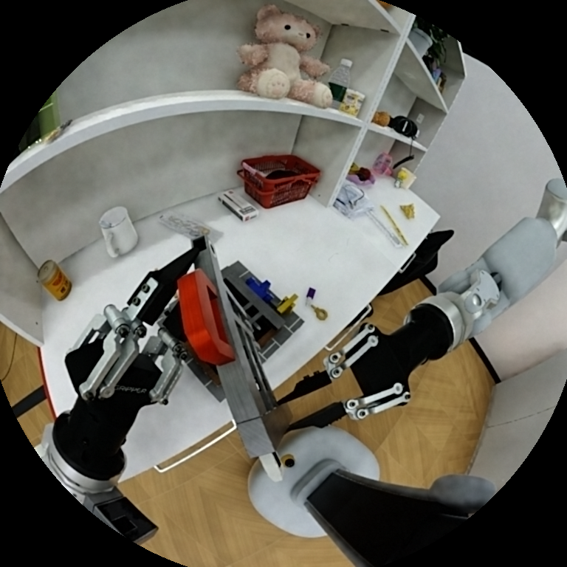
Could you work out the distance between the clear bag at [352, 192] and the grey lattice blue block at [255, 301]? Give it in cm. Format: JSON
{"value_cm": 65.9}

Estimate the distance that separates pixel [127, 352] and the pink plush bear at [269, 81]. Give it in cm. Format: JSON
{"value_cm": 44.7}

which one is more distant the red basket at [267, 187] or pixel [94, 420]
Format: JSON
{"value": "red basket at [267, 187]"}

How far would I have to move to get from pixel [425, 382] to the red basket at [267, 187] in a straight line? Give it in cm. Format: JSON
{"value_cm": 167.0}

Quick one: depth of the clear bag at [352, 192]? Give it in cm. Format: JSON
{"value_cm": 75.3}

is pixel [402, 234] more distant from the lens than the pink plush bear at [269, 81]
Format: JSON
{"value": true}

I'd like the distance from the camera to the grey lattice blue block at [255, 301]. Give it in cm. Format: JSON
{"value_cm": 34.8}

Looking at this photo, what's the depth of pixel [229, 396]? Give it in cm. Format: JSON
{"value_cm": 9.2}

